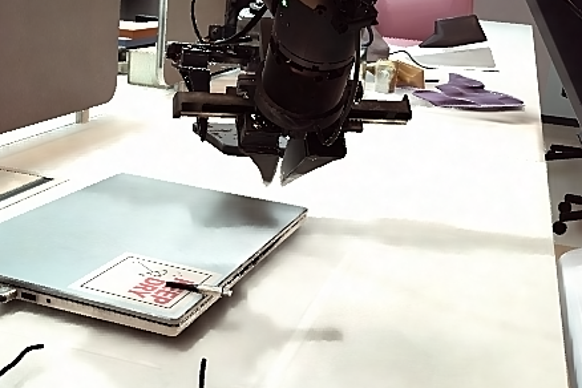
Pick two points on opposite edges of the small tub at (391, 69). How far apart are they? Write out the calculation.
Actual size ≈ 7.5 cm
Opposite edges: (385, 94), (388, 59)
Apparent size = √((388 − 385)² + (94 − 59)²) = 35 px
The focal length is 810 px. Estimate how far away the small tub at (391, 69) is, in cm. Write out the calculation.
Depth = focal length × actual size / apparent size = 810 × 7.5 / 35 = 173.6 cm
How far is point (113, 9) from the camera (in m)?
1.304
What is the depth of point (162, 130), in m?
1.274
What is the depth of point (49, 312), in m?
0.619
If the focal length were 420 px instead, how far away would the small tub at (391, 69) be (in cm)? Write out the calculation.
Depth = focal length × actual size / apparent size = 420 × 7.5 / 35 = 90.0 cm
